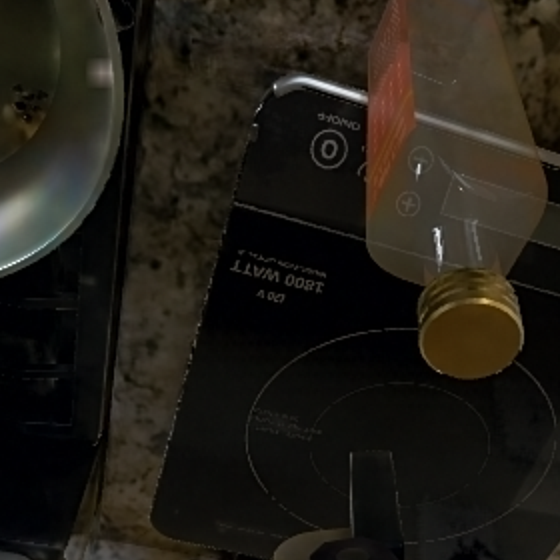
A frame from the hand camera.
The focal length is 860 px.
How far from the camera would you say the stovetop near column 105, row 247 is?

Looks like 53.1 cm.

Which of the spot at column 341, row 251 and the vinegar bottle near column 443, row 215 is at the front, depth-wise?

The closer one is the vinegar bottle near column 443, row 215.

Tell me the distance from the camera to the spot at column 271, row 417.

It's roughly 54.4 cm from the lens.

Distance between the stovetop near column 105, row 247 and the vinegar bottle near column 443, row 215 please

Around 29.7 cm.

Please compute the straight-line distance between the spot at column 75, row 353 and the spot at column 489, row 299.

My estimate is 39.8 cm.

